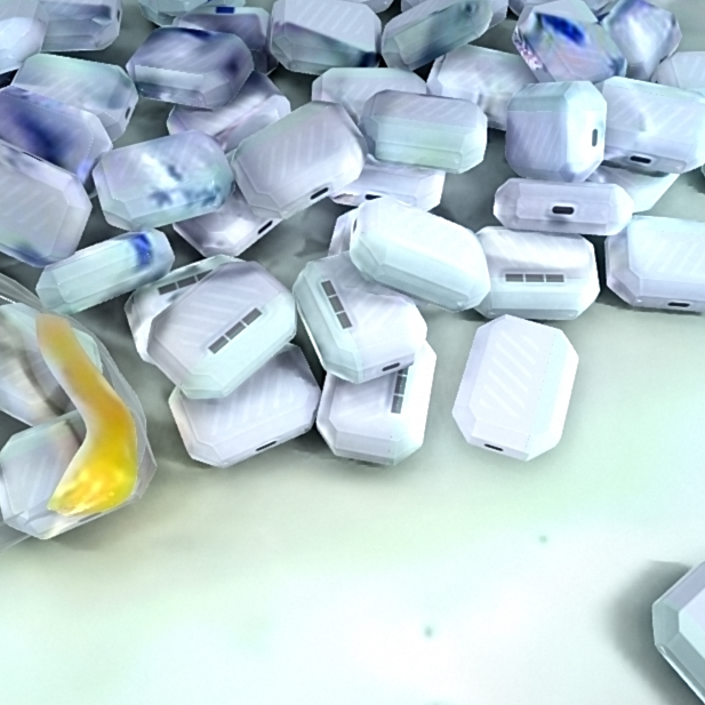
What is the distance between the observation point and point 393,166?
1.116ft

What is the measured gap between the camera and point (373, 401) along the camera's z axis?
0.295 metres

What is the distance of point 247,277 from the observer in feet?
0.978

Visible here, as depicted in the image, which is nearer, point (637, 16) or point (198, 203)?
point (198, 203)

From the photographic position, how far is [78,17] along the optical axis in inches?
15.08

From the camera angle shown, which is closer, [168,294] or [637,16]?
[168,294]

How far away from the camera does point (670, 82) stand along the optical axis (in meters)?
0.373

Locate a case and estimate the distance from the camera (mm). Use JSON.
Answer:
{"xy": [232, 306], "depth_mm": 292}

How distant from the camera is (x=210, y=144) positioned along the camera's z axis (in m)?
0.330

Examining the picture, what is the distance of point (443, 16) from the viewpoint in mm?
366

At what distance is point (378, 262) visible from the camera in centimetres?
27.9

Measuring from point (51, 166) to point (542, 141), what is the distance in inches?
8.52

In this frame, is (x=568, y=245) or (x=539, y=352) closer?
(x=539, y=352)

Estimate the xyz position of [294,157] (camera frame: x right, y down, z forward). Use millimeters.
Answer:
(-25, -85, 321)

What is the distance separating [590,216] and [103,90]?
9.12 inches

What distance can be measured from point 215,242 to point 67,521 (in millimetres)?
135

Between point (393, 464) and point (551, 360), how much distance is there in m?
0.077

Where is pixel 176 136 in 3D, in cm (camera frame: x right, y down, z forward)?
(-7.9, -9.8, 33.2)
